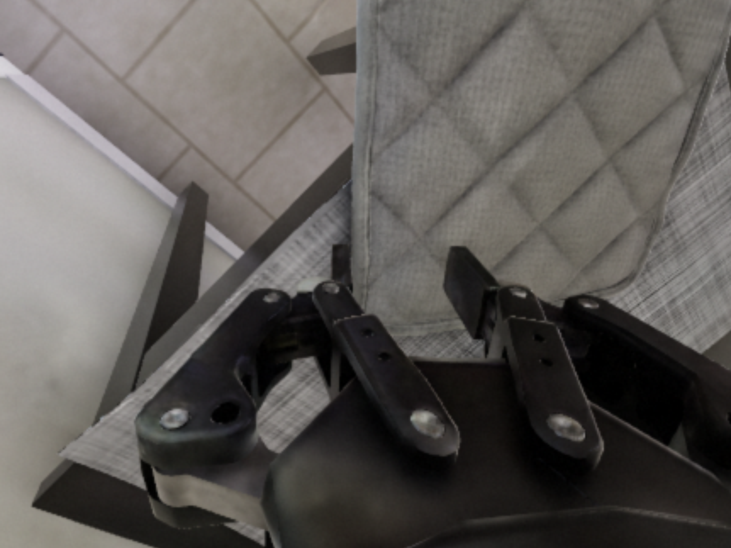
Depth of the surface at x=721, y=80 from the viewer? (in inches) Just the number.
10.0
How much more distant than the surface at x=458, y=465 is the surface at x=409, y=219? (in inches) Just the number.
5.5
In this picture, how far from the camera is the surface at x=641, y=448? (in inches) Just the number.
3.3
how far away is the surface at x=648, y=501 from the surface at x=721, y=80
(in inches) Just the number.
11.4
how far between the surface at x=641, y=448 and the surface at x=458, y=465
(in inches) Just the number.
1.4
